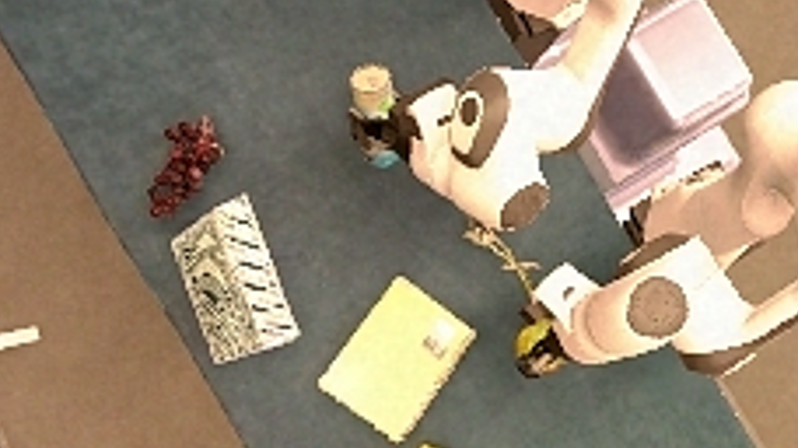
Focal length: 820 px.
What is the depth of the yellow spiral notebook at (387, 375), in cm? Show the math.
Actual size ≈ 20.9 cm
Opposite edges: (357, 416), (439, 305)
Size in pixels = sqrt((439 - 357)^2 + (416 - 305)^2) = 138 px
Depth = focal length * actual size / size in pixels = 820 * 20.9 / 138 = 124.2 cm
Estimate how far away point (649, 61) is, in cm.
140.0
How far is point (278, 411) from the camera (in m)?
1.163
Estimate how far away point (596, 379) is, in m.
1.306
